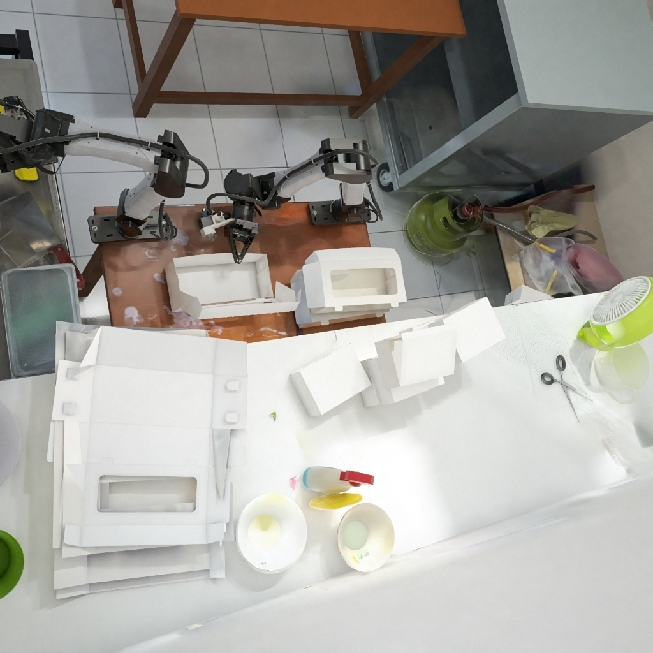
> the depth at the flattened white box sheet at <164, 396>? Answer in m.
approx. 1.56 m
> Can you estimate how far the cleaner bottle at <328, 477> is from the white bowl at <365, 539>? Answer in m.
approx. 0.24 m
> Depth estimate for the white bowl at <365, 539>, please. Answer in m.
approx. 1.78 m
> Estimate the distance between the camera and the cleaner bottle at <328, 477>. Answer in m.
approx. 1.65 m
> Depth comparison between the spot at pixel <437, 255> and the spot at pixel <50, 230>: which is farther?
the spot at pixel <437, 255>
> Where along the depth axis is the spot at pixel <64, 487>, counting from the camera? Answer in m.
approx. 1.41 m
